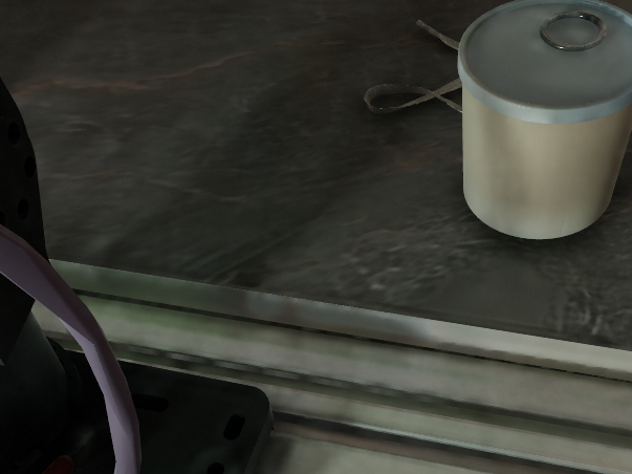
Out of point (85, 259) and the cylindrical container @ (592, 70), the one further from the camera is point (85, 259).
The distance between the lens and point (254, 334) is 396 mm.
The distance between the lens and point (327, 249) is 394 mm.
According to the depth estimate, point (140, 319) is 412 mm from the camera.
